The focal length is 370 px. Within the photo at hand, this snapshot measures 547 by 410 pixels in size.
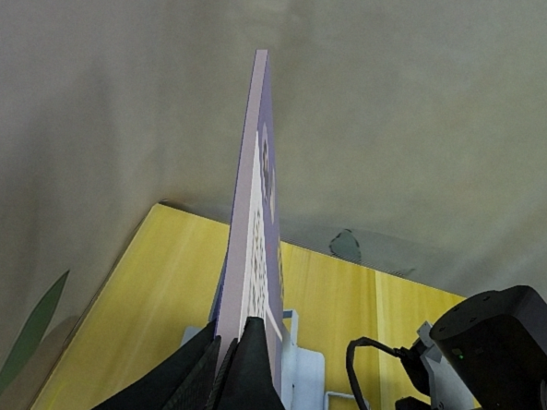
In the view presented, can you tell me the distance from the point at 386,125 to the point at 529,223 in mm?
294

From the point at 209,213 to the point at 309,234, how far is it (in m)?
0.165

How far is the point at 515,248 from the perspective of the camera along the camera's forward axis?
57.2cm

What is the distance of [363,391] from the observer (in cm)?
40.7

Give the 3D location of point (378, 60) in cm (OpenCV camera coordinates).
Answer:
(11.5, -15.6, 39.9)

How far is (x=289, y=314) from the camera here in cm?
38.3

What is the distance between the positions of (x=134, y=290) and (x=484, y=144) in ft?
1.521

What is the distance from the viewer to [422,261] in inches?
24.74

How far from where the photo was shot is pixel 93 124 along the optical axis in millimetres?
276

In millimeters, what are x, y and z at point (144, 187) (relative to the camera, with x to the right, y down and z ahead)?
(-150, -20, 449)

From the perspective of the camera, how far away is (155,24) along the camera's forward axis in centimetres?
31.6

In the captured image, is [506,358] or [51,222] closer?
[506,358]

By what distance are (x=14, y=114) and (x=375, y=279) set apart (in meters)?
0.459

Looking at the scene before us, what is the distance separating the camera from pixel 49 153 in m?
0.232

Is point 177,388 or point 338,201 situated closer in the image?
point 177,388

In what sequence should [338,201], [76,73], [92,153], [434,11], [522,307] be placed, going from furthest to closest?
[338,201], [434,11], [92,153], [76,73], [522,307]

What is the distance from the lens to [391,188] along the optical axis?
531 millimetres
